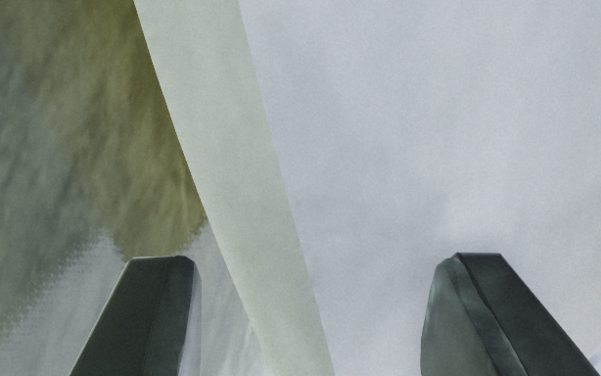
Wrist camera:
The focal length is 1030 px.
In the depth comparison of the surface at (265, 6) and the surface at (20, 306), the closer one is the surface at (265, 6).
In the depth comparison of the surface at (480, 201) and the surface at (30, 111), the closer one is the surface at (480, 201).
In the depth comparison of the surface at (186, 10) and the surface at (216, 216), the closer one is the surface at (186, 10).
